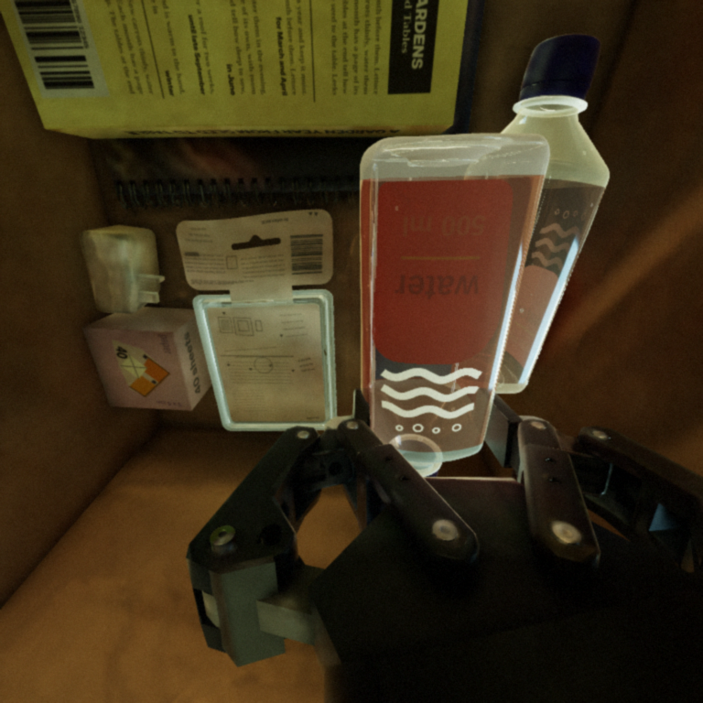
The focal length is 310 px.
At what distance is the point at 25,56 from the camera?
5.64 inches

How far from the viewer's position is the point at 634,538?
0.096 metres

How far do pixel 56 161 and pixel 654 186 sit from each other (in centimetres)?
30.7

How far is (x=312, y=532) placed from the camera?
8.57 inches

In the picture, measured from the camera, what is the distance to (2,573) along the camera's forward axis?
0.547ft

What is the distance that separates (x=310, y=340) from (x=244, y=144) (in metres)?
0.127

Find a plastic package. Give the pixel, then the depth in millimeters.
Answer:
[295, 383], 247 millimeters

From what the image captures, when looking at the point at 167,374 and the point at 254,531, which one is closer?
the point at 254,531

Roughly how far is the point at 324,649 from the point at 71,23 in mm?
245

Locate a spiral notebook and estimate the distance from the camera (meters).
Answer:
[316,169], 0.189 meters

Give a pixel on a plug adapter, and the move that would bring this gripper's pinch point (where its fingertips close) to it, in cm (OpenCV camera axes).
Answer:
(116, 285), offset (-18.0, -6.7, 2.2)

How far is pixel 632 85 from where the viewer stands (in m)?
0.158

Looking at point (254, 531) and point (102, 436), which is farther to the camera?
point (102, 436)

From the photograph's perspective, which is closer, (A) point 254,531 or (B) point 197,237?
(A) point 254,531

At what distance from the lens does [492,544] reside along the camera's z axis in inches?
2.77

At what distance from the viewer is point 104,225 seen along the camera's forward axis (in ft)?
0.699

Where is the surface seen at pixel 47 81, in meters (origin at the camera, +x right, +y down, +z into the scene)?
(-0.143, -0.127, 0.147)

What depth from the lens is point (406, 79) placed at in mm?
144

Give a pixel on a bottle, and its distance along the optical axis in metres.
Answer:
(425,252), 0.104 metres

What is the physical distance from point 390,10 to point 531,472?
0.188 meters

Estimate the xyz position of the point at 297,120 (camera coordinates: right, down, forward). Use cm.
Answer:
(-2.6, -11.2, 15.2)
